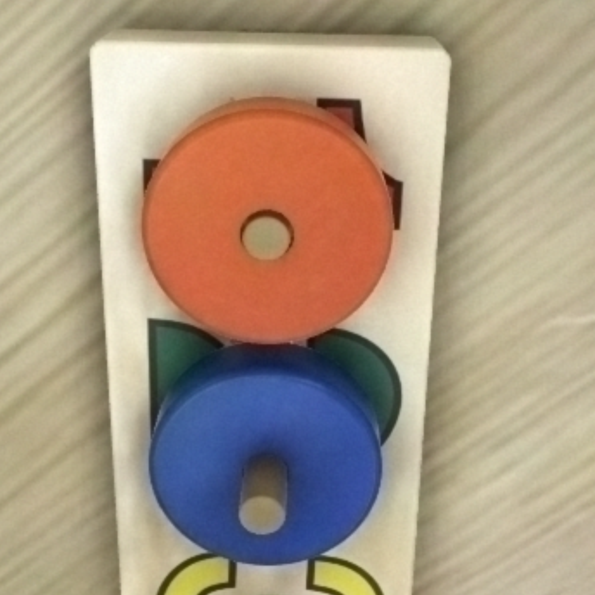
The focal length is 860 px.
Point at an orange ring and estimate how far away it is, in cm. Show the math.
Location: (218, 194)
Edge pixels: (142, 220), (392, 220)
Apparent size = 392 - 142 = 250 px
Physical size ≈ 3.6 cm
Distance = focal length * physical size / apparent size = 860 * 3.6 / 250 = 12.4 cm
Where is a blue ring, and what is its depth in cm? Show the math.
Location: (291, 405)
Edge pixels: (149, 454), (381, 454)
Apparent size = 381 - 149 = 232 px
Physical size ≈ 3.7 cm
Distance = focal length * physical size / apparent size = 860 * 3.7 / 232 = 13.7 cm
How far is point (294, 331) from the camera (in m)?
0.129
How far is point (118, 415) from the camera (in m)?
0.145
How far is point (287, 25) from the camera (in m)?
0.138
